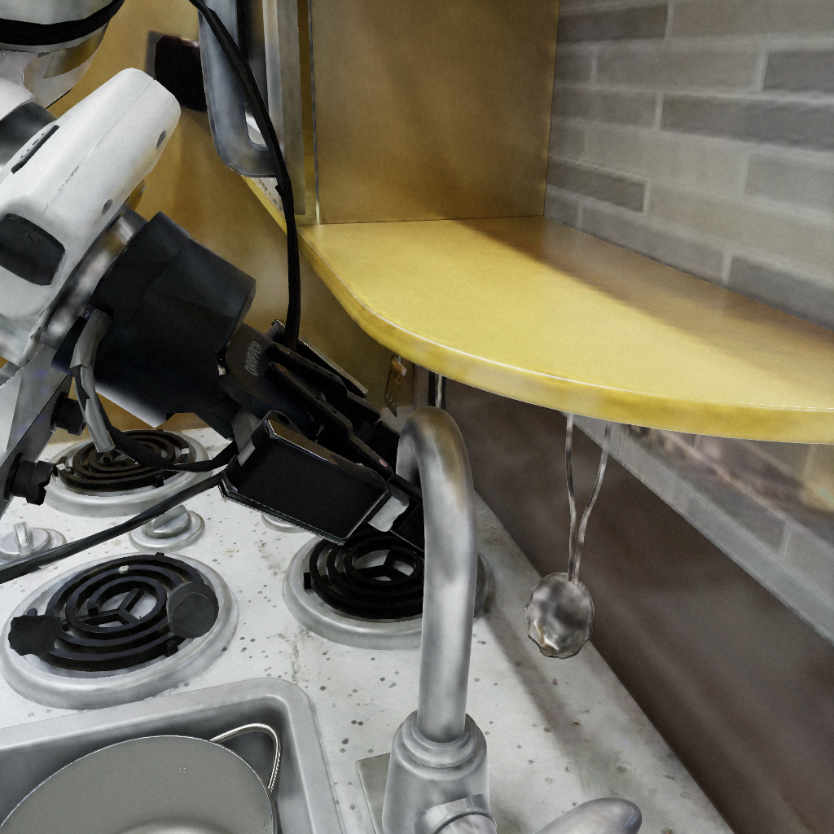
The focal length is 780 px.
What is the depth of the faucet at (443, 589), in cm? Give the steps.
Physical size ≈ 13.0 cm
Endpoints: (428, 405), (456, 739)
Size in pixels = sqrt((456 - 428)^2 + (739 - 405)^2) = 335 px
Depth = focal length * physical size / size in pixels = 780 * 13.0 / 335 = 30.3 cm
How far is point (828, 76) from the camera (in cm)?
23.0
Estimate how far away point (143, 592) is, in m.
0.498
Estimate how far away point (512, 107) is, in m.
0.388
